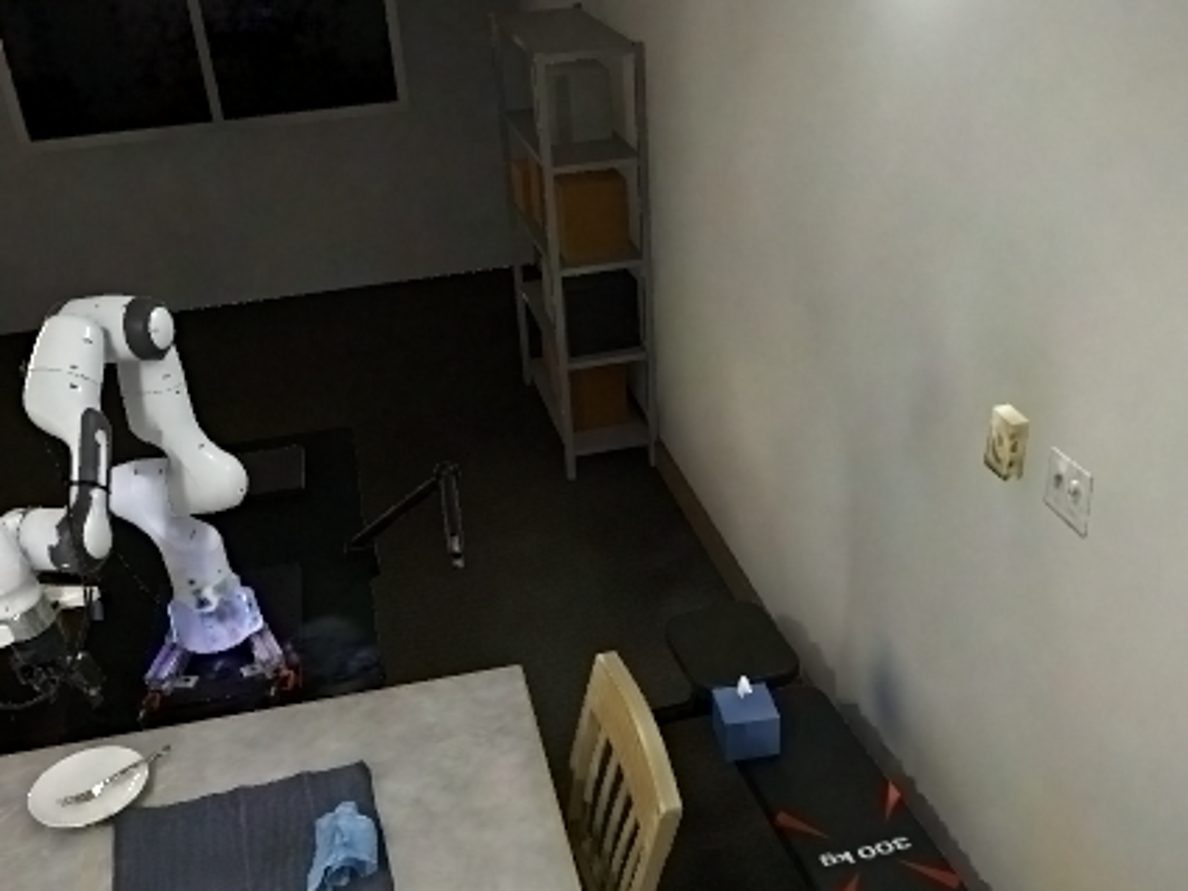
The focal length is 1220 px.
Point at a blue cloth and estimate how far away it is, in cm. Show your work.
Position in the image: (345, 842)
Endpoints: (342, 805), (342, 884)
Size in the image = 884 - 805 = 79 px
Actual size ≈ 12.2 cm
Distance from the camera = focal length × actual size / size in the image = 1220 × 12.2 / 79 = 188.4 cm
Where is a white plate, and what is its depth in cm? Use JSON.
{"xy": [60, 786], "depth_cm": 212.1}
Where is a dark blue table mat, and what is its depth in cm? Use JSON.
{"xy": [252, 839], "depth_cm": 199.4}
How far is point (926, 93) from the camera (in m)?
2.121
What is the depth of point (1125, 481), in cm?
173.9
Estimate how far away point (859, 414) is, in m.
2.653
